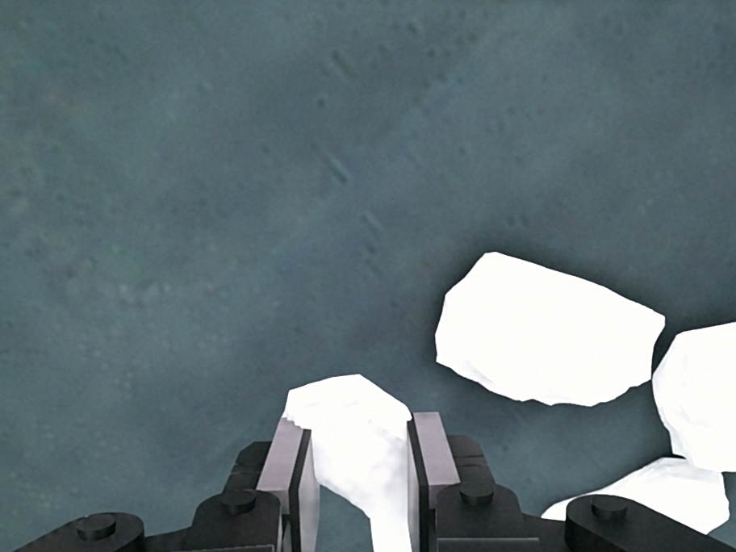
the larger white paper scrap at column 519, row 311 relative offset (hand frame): 4 centimeters to the right, 3 centimeters up, 3 centimeters forward.
